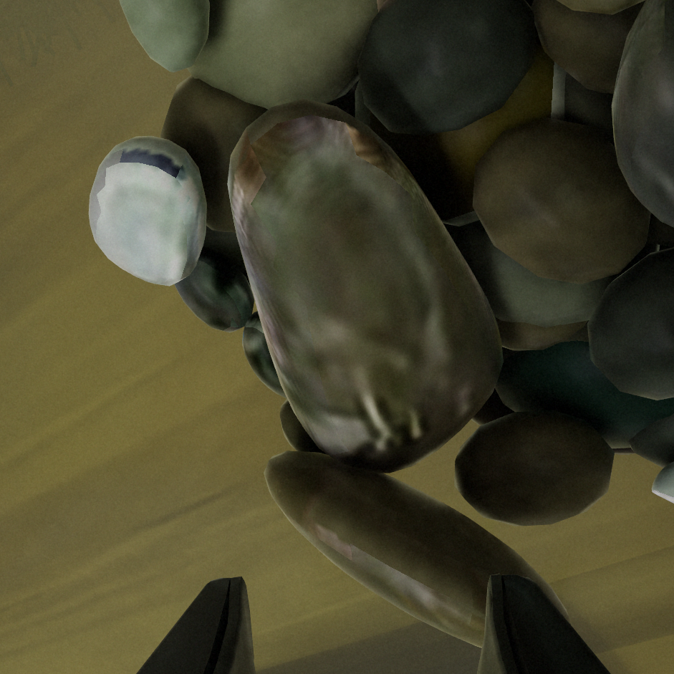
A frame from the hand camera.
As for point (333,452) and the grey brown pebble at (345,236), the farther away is point (333,452).
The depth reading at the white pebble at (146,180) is 17.0cm.
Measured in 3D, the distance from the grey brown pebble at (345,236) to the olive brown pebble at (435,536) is 5.2cm.
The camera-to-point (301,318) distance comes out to 16.3cm.
